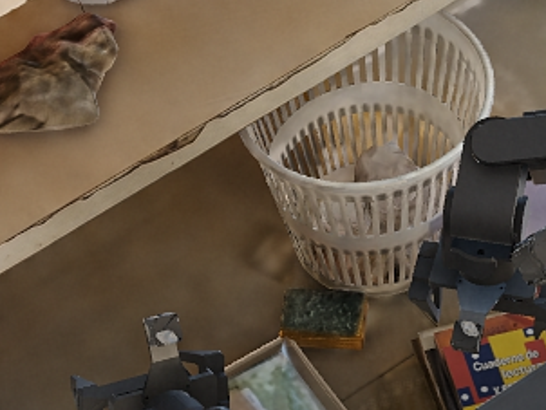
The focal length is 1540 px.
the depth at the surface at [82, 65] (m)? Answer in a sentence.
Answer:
That's 1.63 m.
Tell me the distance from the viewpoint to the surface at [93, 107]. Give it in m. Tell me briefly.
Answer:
Maybe 1.59 m.
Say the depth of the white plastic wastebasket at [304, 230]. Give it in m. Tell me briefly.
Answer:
1.79 m or so.
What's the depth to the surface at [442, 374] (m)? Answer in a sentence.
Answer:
The camera is 1.77 m from the surface at [442, 374].
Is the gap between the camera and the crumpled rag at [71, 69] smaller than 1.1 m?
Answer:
No
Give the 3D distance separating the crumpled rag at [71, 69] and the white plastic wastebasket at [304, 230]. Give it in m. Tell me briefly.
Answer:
Roughly 0.35 m in a straight line.
